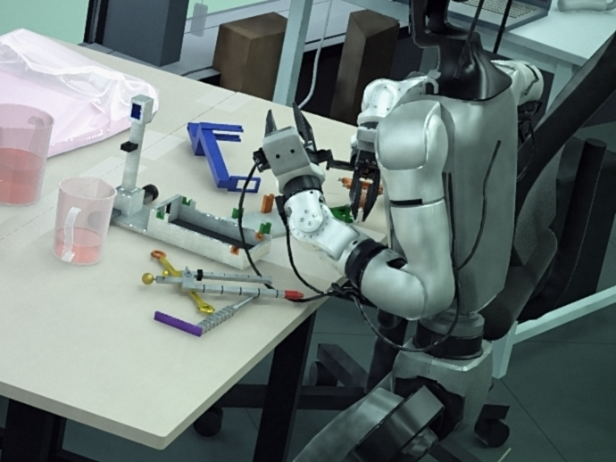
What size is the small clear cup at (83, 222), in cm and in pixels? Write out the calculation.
Actual span ≈ 11.9 cm
Edges: (80, 264), (88, 176)
Span in pixels = √((88 - 80)² + (264 - 176)²) = 88 px
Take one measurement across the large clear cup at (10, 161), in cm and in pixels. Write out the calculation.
Actual span ≈ 14.4 cm
Edges: (2, 204), (22, 105)
Span in pixels = √((22 - 2)² + (204 - 105)²) = 101 px
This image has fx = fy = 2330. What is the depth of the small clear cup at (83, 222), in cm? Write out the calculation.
Distance from the camera = focal length · actual span / span in pixels = 2330 · 11.9 / 88 = 315.1 cm
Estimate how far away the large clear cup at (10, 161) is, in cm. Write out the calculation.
Distance from the camera = focal length · actual span / span in pixels = 2330 · 14.4 / 101 = 332.2 cm
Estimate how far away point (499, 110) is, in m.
2.950
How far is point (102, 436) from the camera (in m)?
4.250
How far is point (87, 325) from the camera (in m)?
2.836
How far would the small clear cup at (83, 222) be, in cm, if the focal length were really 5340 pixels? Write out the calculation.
Distance from the camera = focal length · actual span / span in pixels = 5340 · 11.9 / 88 = 722.1 cm
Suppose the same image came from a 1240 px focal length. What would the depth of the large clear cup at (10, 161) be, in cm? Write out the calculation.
Distance from the camera = focal length · actual span / span in pixels = 1240 · 14.4 / 101 = 176.8 cm
